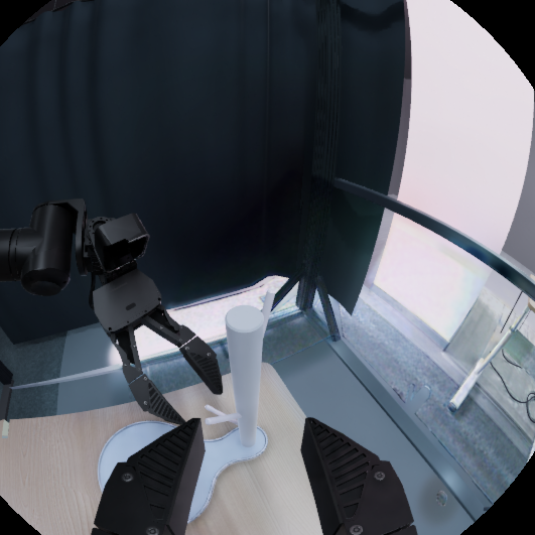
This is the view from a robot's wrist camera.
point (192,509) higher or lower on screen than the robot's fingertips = Lower
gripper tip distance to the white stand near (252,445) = 0.203 metres
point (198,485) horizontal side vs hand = Left
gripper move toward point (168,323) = 0.102 metres to the left / 0.016 metres up / 0.161 metres forward
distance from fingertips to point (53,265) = 0.287 metres
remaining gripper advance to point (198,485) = 0.083 metres
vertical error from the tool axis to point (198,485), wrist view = 0.188 metres down
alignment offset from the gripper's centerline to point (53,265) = 0.247 metres to the left / 0.091 metres up
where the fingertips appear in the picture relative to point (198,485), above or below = Above
